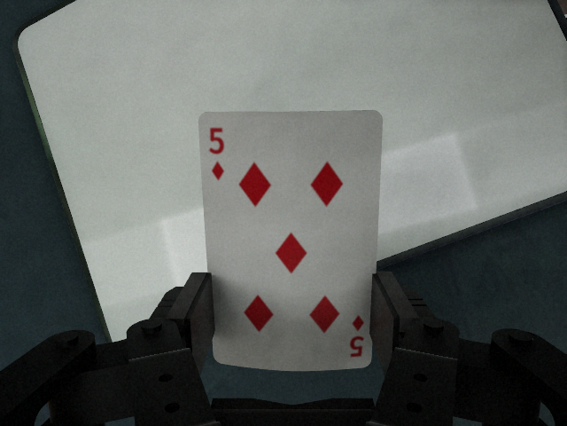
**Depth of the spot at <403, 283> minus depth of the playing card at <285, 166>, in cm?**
11.4

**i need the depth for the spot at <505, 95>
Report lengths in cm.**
24.0

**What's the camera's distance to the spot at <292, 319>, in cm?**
15.2

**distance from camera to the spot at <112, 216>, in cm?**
28.5

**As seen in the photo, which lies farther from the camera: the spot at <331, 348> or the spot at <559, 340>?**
spot at <559, 340>

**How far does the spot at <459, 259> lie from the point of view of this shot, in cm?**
24.6

